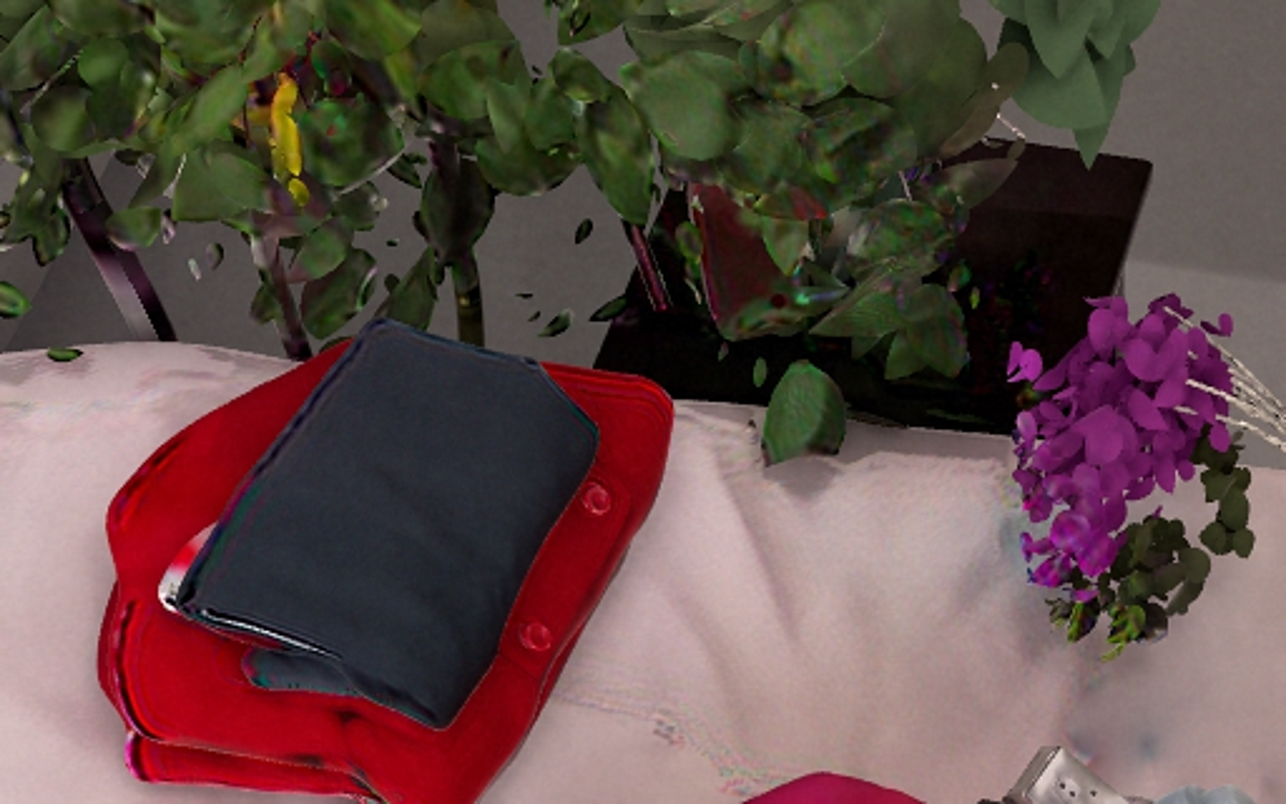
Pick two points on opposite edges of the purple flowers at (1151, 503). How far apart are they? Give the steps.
Physical size: about 21.7 cm
Endpoints: (1142, 319), (1159, 640)
Size in the image = sqrt((1159 - 1142)^2 + (640 - 319)^2) = 321 px
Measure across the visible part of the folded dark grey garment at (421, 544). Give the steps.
Physical size: about 21.1 cm
Endpoints: (281, 430), (509, 616)
Size in the image = sqrt((509 - 281)^2 + (616 - 430)^2) = 294 px
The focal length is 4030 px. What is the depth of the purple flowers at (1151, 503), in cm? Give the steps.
Distance from the camera = focal length * physical size / size in the image = 4030 * 21.7 / 321 = 272.4 cm
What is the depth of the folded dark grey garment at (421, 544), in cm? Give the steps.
Distance from the camera = focal length * physical size / size in the image = 4030 * 21.1 / 294 = 289.2 cm
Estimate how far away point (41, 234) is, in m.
2.98
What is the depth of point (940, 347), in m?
2.93
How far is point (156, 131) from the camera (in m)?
2.84
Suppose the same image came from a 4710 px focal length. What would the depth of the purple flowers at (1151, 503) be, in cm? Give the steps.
Distance from the camera = focal length * physical size / size in the image = 4710 * 21.7 / 321 = 318.4 cm
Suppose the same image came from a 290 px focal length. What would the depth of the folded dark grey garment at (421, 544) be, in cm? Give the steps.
Distance from the camera = focal length * physical size / size in the image = 290 * 21.1 / 294 = 20.8 cm
